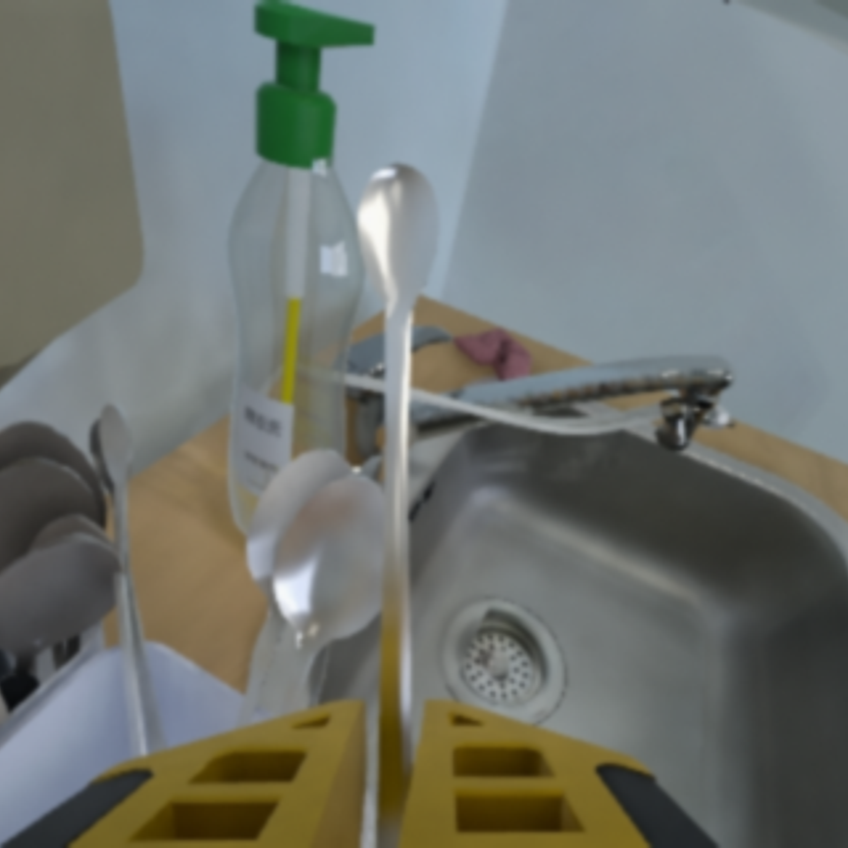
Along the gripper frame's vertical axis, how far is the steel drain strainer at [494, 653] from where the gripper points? 23.5 cm down
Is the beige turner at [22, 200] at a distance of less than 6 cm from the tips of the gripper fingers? no
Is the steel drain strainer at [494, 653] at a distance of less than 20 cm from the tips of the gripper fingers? no
